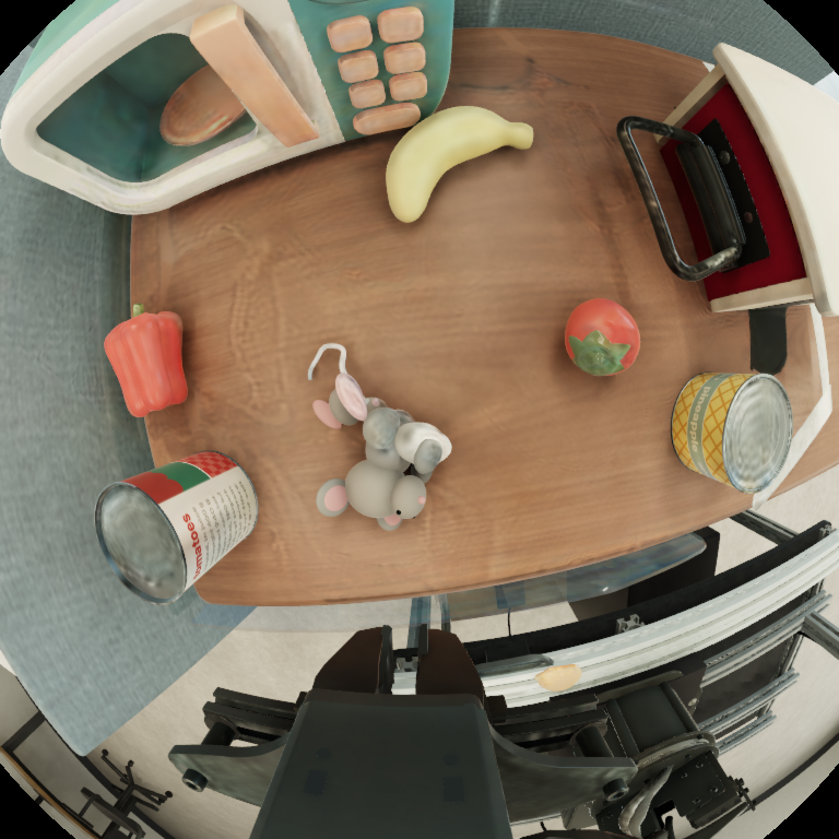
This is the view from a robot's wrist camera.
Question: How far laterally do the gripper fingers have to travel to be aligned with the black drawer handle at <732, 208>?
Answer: Should be 174 millimetres to the right.

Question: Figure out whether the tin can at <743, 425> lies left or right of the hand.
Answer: Right, no doubt.

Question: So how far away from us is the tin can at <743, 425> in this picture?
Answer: The tin can at <743, 425> sits about 143 millimetres away.

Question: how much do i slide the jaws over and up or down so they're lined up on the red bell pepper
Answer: Move 144 millimetres to the left and 117 millimetres up to align with the red bell pepper.

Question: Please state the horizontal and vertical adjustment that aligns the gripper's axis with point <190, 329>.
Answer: The in-plane displacement from the gripper axis to point <190, 329> amounts to 140 millimetres to the left and 130 millimetres up.

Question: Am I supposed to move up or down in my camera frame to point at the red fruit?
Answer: Up, in the image.

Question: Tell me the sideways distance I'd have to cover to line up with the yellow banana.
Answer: Estimate: 13 millimetres to the right.

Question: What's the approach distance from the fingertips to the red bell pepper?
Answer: Around 60 millimetres to go.

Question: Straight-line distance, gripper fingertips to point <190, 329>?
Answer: Approximately 213 millimetres.

